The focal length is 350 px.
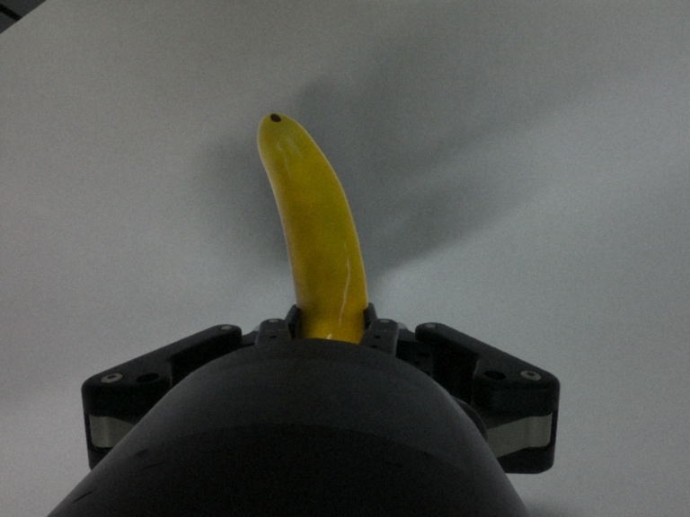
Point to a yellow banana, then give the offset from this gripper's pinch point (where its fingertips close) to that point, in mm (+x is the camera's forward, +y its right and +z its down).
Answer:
(302, 188), offset (-37, -13, -67)

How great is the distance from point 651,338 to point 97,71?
390 millimetres

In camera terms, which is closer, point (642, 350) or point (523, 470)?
point (523, 470)

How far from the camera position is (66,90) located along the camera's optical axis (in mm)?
210

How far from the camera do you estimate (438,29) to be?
199mm

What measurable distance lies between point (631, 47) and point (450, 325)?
0.630 ft

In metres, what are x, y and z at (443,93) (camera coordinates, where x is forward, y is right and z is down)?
(0.207, 0.058, -0.096)

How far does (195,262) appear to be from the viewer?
0.232 metres

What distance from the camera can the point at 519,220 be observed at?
0.222 metres

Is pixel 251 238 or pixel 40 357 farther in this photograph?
pixel 40 357

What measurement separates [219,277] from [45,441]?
19.0cm

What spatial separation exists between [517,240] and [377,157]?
103 millimetres

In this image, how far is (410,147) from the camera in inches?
8.41

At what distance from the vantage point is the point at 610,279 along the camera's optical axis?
0.753 feet

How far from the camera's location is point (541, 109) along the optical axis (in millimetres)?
208

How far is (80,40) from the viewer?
204mm

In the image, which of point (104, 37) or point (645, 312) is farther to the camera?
point (645, 312)

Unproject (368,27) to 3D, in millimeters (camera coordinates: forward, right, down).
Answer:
(200, 13, -131)
